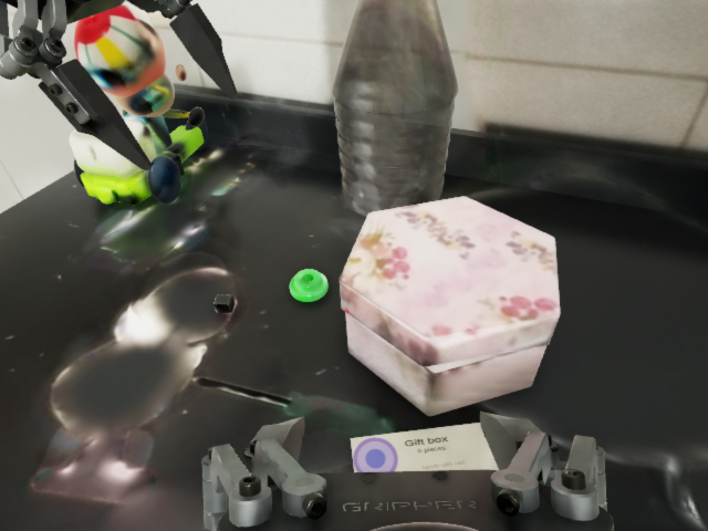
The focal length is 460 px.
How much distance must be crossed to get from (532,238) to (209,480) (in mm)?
262

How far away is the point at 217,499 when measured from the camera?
0.479 feet

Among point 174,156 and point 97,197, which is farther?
point 174,156

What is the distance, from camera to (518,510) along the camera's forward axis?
10.5cm

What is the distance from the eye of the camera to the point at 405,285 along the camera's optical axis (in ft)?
0.955

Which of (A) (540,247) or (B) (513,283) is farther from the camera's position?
(A) (540,247)

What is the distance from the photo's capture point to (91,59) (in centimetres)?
43.0

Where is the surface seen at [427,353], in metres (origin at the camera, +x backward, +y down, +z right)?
(-0.268, 0.051, 0.043)

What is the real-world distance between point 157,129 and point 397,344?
387mm

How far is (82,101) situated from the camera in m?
0.221

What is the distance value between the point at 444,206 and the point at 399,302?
4.38 inches

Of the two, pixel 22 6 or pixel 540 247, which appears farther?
pixel 540 247

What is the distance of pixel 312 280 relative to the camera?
385 mm

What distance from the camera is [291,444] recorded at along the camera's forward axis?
0.593 feet

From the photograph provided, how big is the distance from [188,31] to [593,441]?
0.322 m

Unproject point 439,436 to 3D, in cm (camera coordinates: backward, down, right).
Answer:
(-28.9, 10.8, 5.4)

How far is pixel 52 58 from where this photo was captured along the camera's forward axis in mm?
213
